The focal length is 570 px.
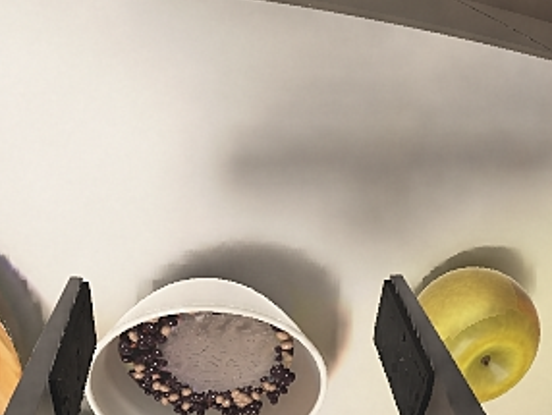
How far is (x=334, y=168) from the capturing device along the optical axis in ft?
0.940

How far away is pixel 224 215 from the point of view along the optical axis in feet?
0.965

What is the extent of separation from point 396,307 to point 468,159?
16.0cm

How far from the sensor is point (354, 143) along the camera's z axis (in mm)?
280

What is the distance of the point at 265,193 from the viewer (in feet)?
0.951

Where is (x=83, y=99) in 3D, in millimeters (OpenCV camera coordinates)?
(-91, -51, 253)

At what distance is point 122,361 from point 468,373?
0.187 meters

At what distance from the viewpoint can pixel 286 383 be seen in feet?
1.024

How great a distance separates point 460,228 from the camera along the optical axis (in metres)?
0.315

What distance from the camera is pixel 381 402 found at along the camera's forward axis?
390 millimetres

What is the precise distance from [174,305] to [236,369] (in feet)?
0.257

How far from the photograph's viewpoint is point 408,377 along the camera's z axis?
145 millimetres

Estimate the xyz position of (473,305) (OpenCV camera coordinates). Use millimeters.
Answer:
(102, 51, 278)

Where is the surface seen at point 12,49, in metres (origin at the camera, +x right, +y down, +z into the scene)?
(-0.122, -0.073, 0.236)

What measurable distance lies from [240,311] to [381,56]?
13.4cm

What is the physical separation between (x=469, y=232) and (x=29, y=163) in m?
0.245

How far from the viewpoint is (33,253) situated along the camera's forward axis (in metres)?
0.296
